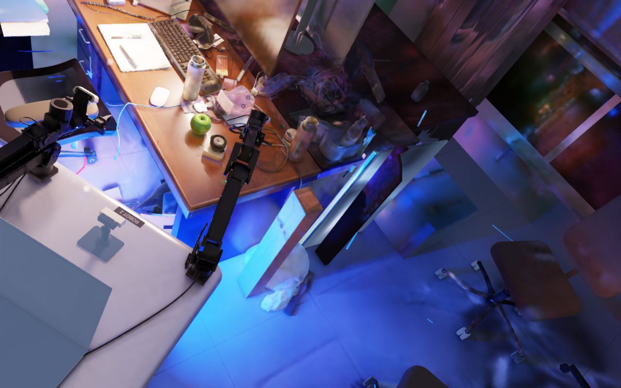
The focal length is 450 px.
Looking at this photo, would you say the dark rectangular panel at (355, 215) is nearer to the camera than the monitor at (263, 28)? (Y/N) N
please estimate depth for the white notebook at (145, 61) 1.91 m
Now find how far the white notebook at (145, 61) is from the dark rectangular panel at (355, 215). 1.20 m
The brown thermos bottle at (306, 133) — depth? 1.77 m
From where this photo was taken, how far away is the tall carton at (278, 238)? 1.90 m
